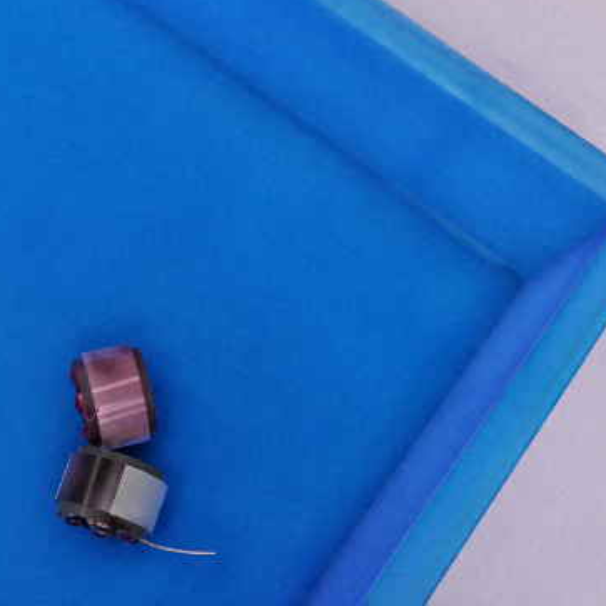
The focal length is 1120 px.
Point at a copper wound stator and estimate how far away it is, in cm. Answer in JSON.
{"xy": [114, 508], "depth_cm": 37.2}
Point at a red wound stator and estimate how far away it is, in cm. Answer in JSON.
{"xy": [116, 374], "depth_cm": 38.6}
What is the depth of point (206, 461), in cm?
41.6
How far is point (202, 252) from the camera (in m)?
0.44
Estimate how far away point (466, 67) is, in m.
0.40
